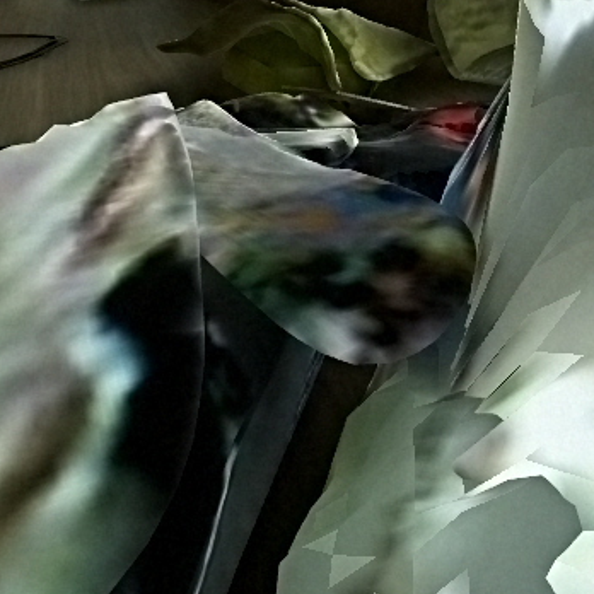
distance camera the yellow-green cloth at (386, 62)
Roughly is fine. 43 cm
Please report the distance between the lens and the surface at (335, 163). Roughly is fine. 27 cm
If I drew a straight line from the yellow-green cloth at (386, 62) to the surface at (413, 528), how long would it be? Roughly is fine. 40 cm
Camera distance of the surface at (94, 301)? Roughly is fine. 12 cm
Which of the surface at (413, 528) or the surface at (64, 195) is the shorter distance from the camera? the surface at (413, 528)
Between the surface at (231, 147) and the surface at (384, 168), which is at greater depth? the surface at (384, 168)
